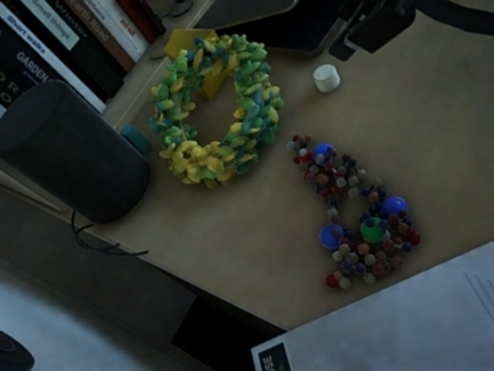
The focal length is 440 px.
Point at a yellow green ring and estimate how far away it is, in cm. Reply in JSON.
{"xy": [242, 153], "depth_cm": 47.6}
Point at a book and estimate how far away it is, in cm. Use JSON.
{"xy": [73, 82], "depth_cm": 63.8}
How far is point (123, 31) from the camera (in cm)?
69.2
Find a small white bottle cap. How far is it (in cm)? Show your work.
Position in the image: (326, 74)
Edges: (321, 66), (331, 90)
Size in pixels = √((331 − 321)² + (90 − 66)²) = 26 px
Actual size ≈ 3.0 cm
Depth = focal length × actual size / size in pixels = 440 × 3.0 / 26 = 50.8 cm
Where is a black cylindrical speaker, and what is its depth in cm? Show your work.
Position in the image: (46, 119)
Edges: (13, 102), (129, 212)
Size in pixels = √((129 − 13)² + (212 − 102)²) = 160 px
Actual size ≈ 17.7 cm
Depth = focal length × actual size / size in pixels = 440 × 17.7 / 160 = 48.7 cm
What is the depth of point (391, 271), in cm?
36.4
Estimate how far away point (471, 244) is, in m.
0.347
